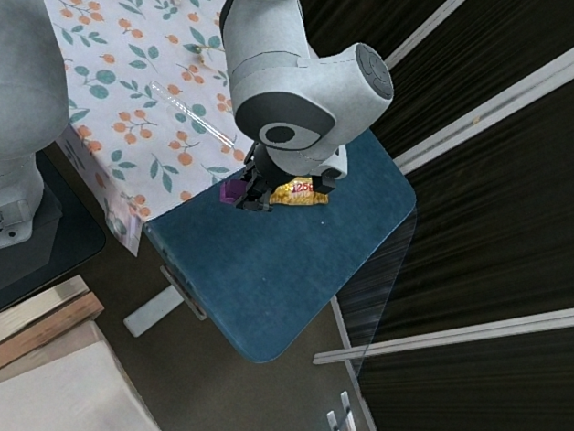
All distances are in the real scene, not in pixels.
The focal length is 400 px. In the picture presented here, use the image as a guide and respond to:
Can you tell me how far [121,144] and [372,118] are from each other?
459mm

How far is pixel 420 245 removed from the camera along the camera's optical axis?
1190 millimetres

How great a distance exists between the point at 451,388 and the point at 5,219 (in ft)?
3.728

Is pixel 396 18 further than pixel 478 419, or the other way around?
pixel 396 18

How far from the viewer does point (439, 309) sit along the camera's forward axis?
114.3 cm

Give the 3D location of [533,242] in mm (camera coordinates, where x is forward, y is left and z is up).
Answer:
(947, -582, -63)

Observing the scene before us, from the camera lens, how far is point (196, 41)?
2.908ft

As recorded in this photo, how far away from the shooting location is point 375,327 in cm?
134.0

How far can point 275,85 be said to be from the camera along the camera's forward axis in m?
0.393

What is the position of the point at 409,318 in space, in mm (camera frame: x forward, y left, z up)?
(1227, -379, -319)

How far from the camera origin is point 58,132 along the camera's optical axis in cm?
30.5

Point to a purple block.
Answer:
(228, 193)

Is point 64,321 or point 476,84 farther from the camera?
point 476,84

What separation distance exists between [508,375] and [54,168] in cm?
134.7

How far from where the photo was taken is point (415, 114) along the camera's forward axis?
1.258 metres

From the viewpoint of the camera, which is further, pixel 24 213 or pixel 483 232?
pixel 483 232

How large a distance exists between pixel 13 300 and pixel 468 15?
4.883ft

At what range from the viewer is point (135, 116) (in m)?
0.731

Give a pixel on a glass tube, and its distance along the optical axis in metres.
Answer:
(212, 131), 0.792 metres
